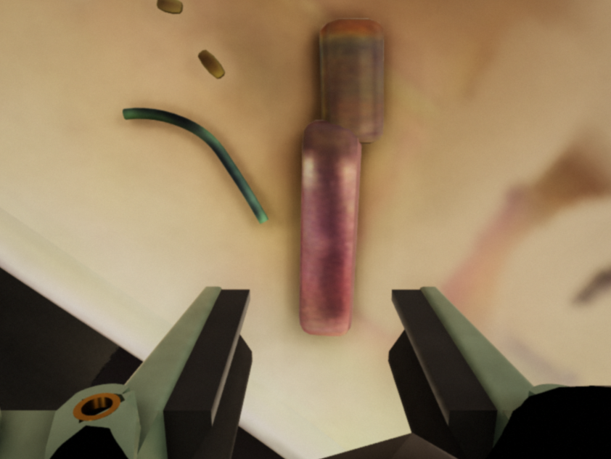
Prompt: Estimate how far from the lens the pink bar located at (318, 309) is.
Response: 14.8 centimeters

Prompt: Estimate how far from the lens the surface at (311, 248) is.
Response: 14.3 centimeters

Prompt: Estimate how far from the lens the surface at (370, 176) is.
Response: 14.7 centimeters

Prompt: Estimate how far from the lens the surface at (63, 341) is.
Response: 67.2 centimeters

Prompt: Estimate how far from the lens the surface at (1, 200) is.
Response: 14.9 centimeters

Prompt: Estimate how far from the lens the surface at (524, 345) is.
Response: 16.2 centimeters

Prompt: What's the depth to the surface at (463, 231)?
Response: 15.1 centimeters

